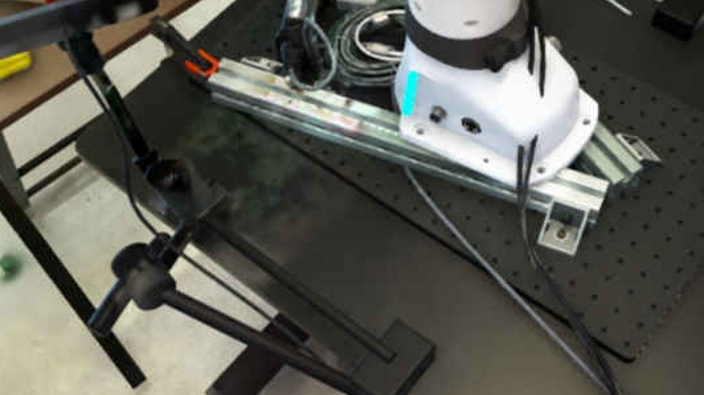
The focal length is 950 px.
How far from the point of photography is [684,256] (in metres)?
0.981

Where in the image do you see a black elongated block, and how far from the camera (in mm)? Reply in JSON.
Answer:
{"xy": [289, 40], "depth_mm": 1109}

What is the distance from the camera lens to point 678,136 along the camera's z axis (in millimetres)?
1059

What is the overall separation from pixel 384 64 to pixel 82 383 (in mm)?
960

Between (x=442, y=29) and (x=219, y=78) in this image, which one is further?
(x=219, y=78)

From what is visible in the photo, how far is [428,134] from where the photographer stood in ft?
3.323

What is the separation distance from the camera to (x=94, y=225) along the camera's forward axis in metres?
1.916

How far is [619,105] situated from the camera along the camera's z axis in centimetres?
108.7

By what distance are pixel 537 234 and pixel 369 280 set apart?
0.182 m

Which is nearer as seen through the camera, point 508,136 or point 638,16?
point 508,136

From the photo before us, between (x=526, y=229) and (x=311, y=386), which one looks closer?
(x=526, y=229)

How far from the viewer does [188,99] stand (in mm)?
1142

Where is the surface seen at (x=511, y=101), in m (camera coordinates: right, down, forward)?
(0.157, -0.095, 0.941)

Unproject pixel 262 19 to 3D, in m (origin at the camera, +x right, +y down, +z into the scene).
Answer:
(-0.112, -0.224, 1.189)

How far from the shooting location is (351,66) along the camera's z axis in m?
1.118

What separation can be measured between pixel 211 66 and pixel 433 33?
1.077 ft

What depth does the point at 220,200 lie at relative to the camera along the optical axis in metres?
1.010

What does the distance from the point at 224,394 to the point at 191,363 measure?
0.396 feet
